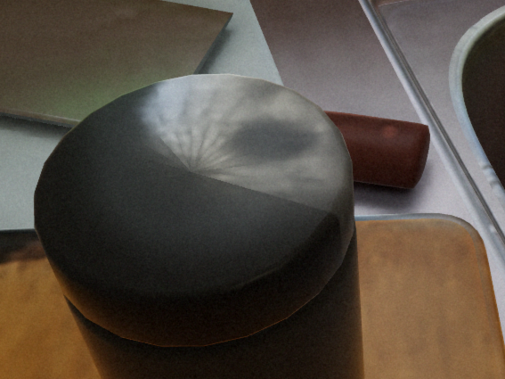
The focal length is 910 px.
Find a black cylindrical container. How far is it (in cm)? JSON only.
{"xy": [255, 236], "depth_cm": 15.7}
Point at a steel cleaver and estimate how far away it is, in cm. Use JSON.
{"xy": [45, 68], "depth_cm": 40.4}
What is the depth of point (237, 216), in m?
0.16
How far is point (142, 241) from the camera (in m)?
0.16
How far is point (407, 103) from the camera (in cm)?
38.7
